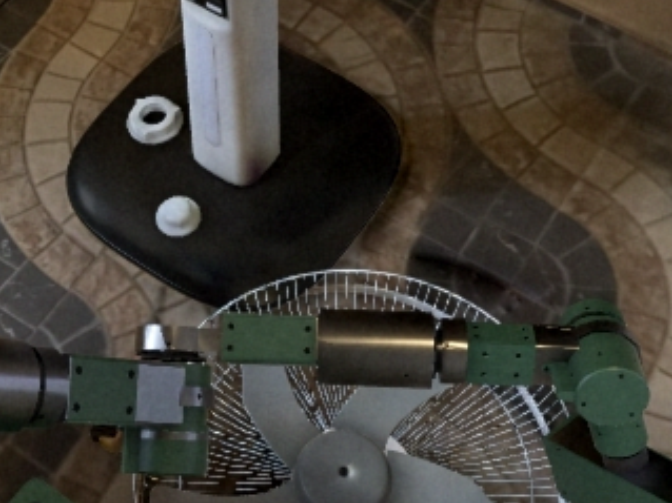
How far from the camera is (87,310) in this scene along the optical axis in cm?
130.8

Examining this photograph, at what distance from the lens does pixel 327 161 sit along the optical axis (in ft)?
4.507

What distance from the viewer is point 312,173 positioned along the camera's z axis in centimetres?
136.4

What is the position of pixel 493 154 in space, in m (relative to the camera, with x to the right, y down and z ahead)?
(0.186, -0.116, 1.438)

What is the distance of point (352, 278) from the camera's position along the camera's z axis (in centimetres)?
134.4

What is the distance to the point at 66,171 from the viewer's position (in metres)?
1.398

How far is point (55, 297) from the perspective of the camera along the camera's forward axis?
1.314 m

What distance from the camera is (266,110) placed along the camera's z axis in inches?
50.10

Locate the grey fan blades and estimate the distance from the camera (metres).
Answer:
[352, 487], 1.161 metres

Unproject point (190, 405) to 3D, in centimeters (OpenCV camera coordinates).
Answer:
(-11.1, 11.7, 91.0)

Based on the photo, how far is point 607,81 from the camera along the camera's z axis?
1.501 metres
